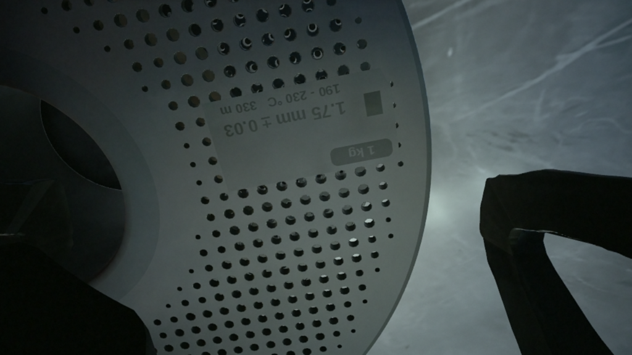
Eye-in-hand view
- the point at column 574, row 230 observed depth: 6.2 centimetres.
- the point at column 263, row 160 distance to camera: 9.7 centimetres.
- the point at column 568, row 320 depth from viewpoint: 7.2 centimetres.
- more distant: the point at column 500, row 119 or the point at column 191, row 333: The point at column 500, row 119.
